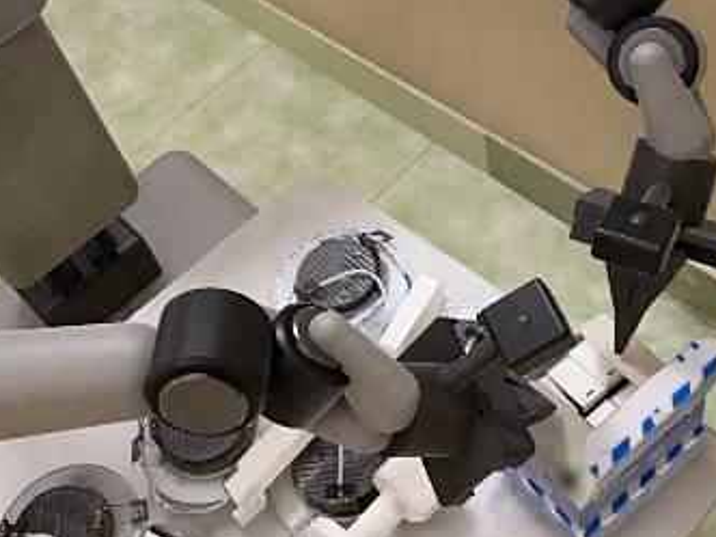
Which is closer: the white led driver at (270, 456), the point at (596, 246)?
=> point at (596, 246)
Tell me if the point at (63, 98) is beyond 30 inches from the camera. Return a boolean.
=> True
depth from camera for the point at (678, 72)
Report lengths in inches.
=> 25.2
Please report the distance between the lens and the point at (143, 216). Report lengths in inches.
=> 56.2
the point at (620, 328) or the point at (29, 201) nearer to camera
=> point at (620, 328)
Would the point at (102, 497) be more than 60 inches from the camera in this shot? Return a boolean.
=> False
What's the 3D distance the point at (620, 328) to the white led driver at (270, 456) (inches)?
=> 10.6
